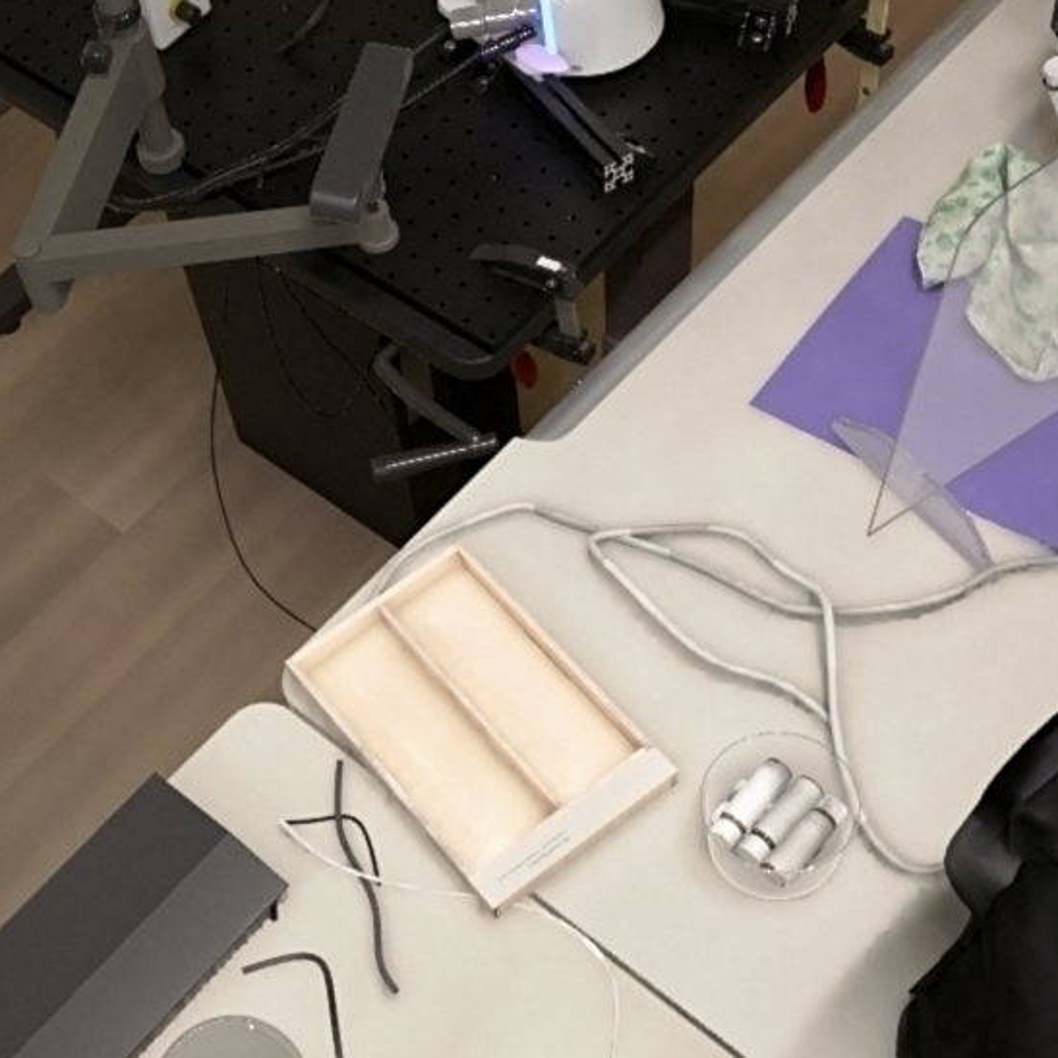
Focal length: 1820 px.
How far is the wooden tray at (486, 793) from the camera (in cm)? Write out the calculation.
Physical size ≈ 18.4 cm
Edges: (392, 797), (564, 652)
Apparent size = sqrt((564 - 392)^2 + (797 - 652)^2) = 225 px
Depth = focal length * physical size / apparent size = 1820 * 18.4 / 225 = 148.8 cm
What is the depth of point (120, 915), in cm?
138.8
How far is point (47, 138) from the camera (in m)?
2.939
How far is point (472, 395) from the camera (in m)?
2.300
